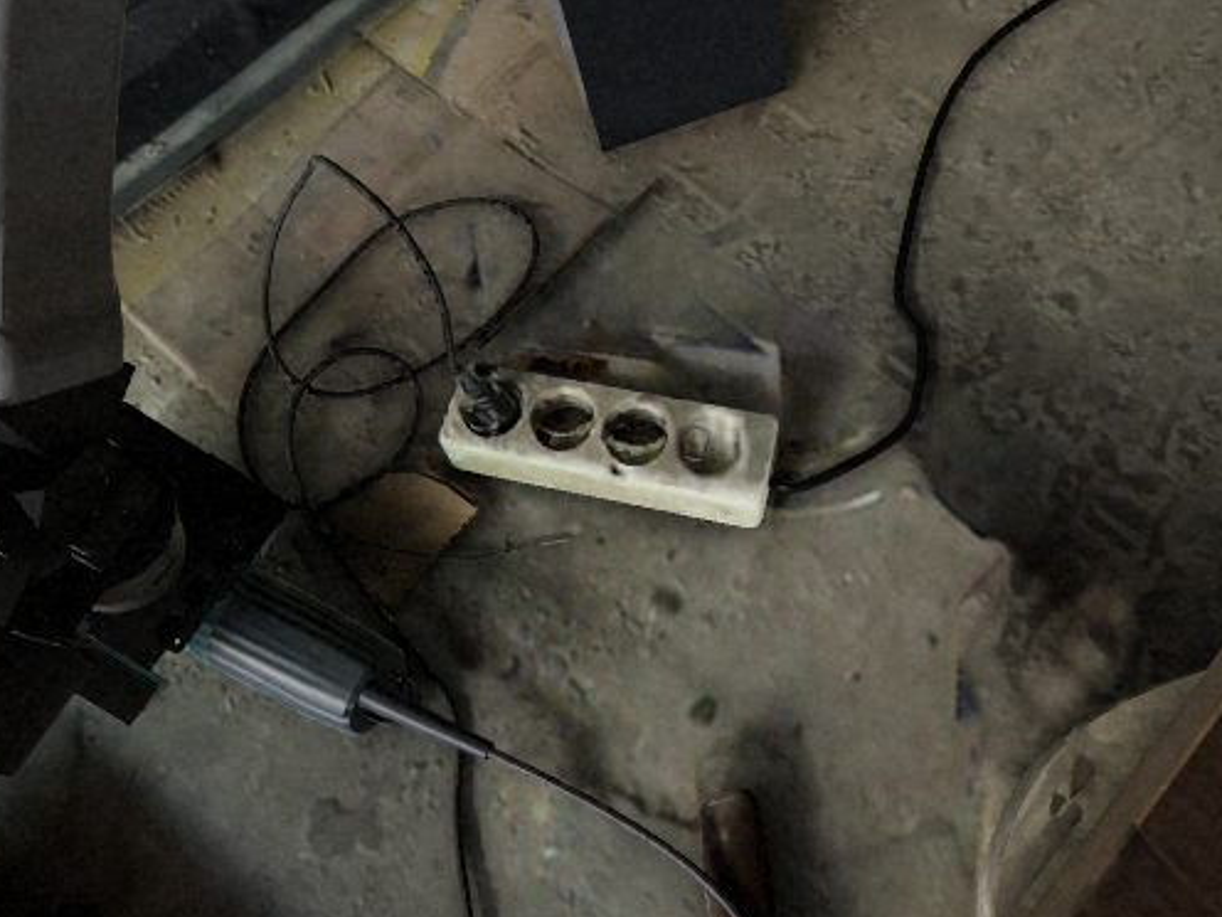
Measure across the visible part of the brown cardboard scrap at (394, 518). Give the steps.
Real span ≈ 6.9 cm
Edges: (352, 566), (430, 478)
Apparent span = √((430 − 352)² + (566 − 478)²) = 118 px
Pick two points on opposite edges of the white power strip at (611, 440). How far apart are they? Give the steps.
Real span ≈ 20.1 cm
Edges: (448, 408), (773, 473)
Apparent span = √((773 − 448)² + (473 − 408)²) = 331 px
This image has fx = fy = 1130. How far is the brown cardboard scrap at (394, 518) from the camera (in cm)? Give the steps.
Distance = focal length × real span / apparent span = 1130 × 6.9 / 118 = 66.1 cm
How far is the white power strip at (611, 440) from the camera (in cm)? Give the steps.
Distance = focal length × real span / apparent span = 1130 × 20.1 / 331 = 68.6 cm
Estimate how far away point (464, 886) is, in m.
0.591
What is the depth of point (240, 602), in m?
0.615
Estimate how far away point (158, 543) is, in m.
0.442
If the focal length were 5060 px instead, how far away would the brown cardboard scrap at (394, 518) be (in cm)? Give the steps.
Distance = focal length × real span / apparent span = 5060 × 6.9 / 118 = 295.9 cm
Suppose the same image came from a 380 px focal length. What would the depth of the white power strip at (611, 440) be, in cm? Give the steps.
Distance = focal length × real span / apparent span = 380 × 20.1 / 331 = 23.1 cm
